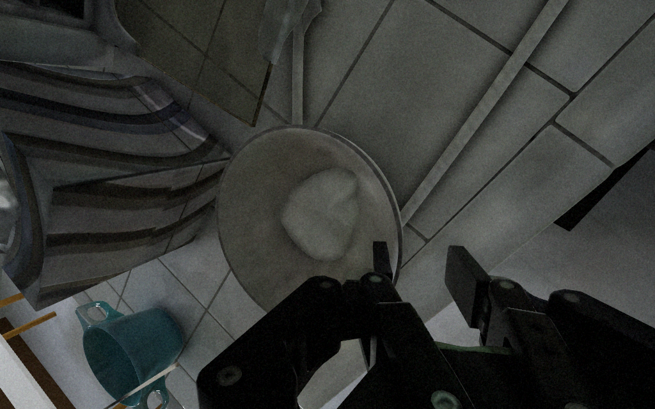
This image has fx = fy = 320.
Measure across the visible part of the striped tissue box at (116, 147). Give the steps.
True size: about 16.0 cm
Edges: (116, 73), (116, 276)
Size in pixels = 276 - 73 = 203 px
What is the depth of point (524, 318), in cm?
8.8
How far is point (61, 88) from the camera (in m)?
0.21
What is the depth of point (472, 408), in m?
0.06
